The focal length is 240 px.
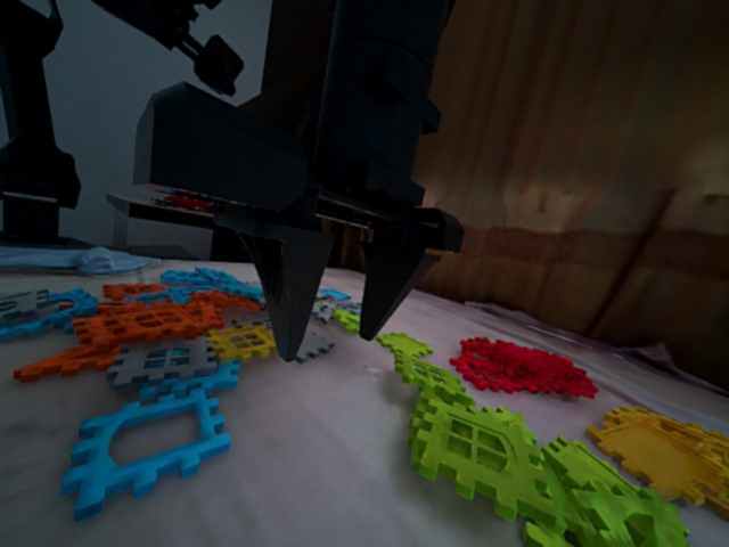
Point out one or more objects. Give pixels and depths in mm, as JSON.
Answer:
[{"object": "lime triangle tile", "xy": [596, 505], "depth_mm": 107}, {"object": "lime green tile", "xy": [404, 347], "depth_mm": 274}, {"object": "red tile", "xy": [573, 390], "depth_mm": 226}, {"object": "blue frame tile", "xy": [91, 498], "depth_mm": 86}]

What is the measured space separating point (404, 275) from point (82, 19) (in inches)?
74.17

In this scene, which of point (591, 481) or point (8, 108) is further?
point (8, 108)

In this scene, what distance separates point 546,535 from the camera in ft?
0.34

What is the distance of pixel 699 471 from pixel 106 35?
6.772ft

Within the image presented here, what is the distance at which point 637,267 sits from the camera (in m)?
0.43

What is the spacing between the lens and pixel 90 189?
1177 mm

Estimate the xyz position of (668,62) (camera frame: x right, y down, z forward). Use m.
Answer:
(0.525, -0.365, 0.419)

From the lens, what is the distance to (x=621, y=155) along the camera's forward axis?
0.45 meters

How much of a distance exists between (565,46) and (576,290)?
50.2 centimetres

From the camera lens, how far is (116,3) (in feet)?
0.76

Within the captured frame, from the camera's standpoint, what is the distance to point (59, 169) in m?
0.41

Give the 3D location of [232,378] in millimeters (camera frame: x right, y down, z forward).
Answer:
(-88, 70, 162)

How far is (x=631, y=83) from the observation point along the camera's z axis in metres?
0.44

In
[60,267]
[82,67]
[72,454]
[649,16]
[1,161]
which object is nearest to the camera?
[72,454]

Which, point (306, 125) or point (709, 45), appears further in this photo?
point (709, 45)

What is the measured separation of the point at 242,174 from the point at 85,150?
175.2 centimetres

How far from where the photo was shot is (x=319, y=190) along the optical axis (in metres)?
0.10
